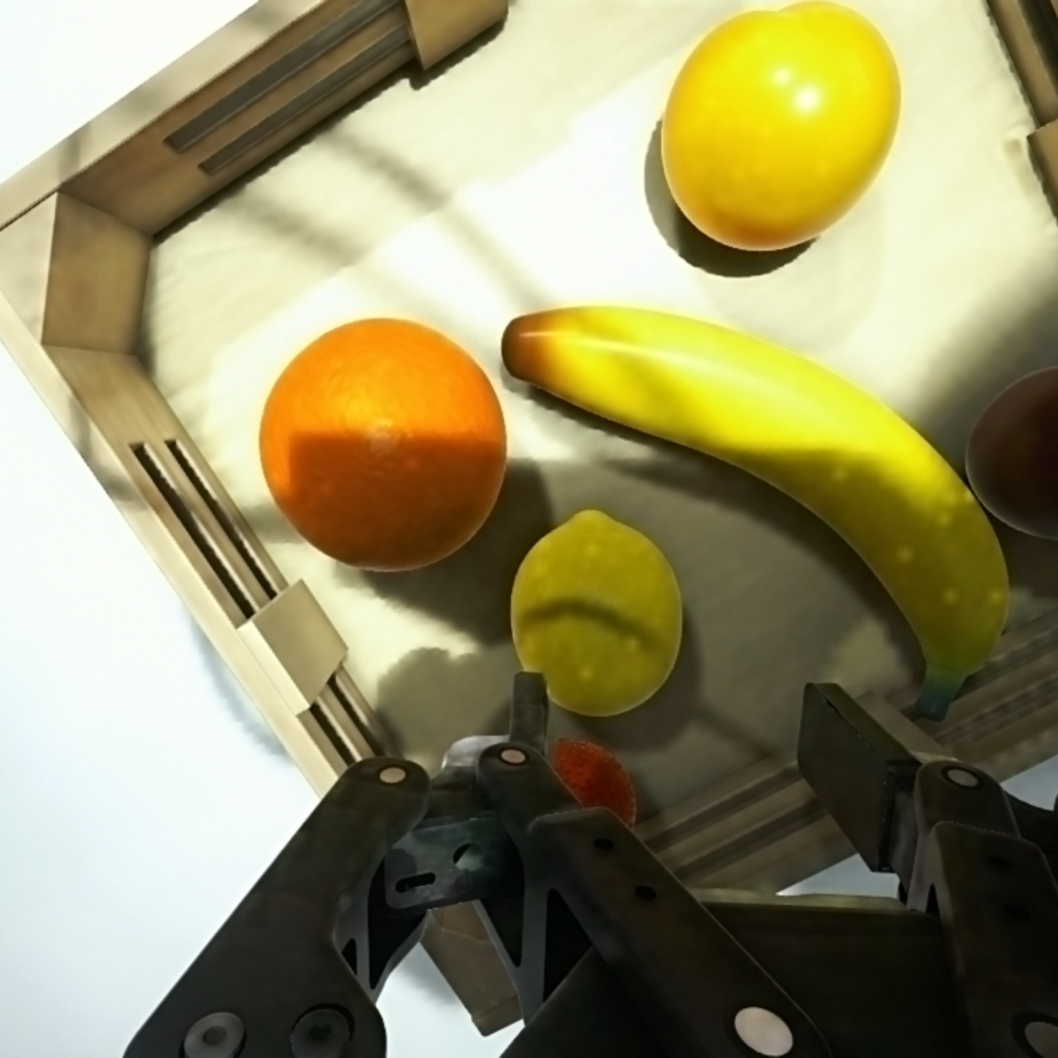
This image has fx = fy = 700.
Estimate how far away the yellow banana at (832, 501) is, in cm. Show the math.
Physical size ≈ 15.3 cm
Opposite edges: (596, 305), (998, 639)
Size in pixels = sqrt((998 - 596)^2 + (639 - 305)^2) = 523 px
Distance from the camera = focal length * physical size / size in pixels = 700 * 15.3 / 523 = 20.5 cm
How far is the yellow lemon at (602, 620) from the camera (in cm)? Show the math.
Physical size ≈ 5.5 cm
Opposite edges: (533, 545), (661, 685)
Size in pixels = sqrt((661 - 533)^2 + (685 - 545)^2) = 190 px
Distance from the camera = focal length * physical size / size in pixels = 700 * 5.5 / 190 = 20.3 cm
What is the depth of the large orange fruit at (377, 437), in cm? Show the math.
Physical size ≈ 6.7 cm
Opposite edges: (296, 356), (474, 534)
Size in pixels = sqrt((474 - 296)^2 + (534 - 356)^2) = 252 px
Distance from the camera = focal length * physical size / size in pixels = 700 * 6.7 / 252 = 18.6 cm
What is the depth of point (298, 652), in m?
0.215
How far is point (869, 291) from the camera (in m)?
0.226
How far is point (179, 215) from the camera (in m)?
0.225
